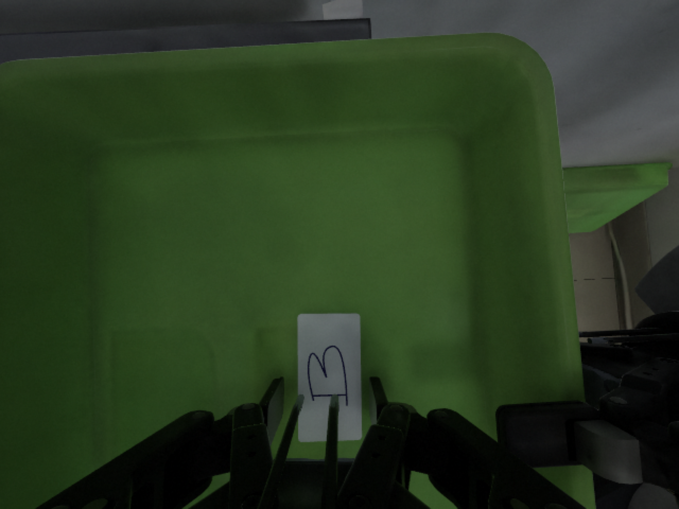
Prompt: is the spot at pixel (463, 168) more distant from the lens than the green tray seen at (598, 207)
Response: No

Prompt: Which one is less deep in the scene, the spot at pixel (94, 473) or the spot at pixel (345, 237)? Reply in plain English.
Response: Looks like the spot at pixel (94, 473).

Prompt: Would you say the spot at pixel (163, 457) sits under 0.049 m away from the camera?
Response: No

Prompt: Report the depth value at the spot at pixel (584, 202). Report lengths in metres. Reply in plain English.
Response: About 0.704 m.

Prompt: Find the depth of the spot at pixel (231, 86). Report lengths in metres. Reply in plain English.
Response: Somewhere near 0.136 m.

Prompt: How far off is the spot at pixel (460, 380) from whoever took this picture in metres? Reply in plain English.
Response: About 0.163 m.

